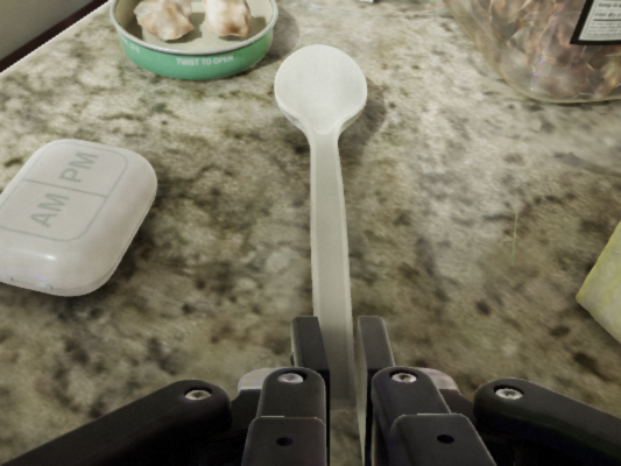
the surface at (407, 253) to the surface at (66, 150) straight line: 4.7 inches
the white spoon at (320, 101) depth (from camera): 10.7 inches
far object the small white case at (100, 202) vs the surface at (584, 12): The surface at (584, 12)
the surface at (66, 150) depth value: 8.6 inches
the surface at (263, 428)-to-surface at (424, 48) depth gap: 8.7 inches
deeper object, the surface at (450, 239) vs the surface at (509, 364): The surface at (450, 239)
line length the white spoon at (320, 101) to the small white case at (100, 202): 4.2 inches
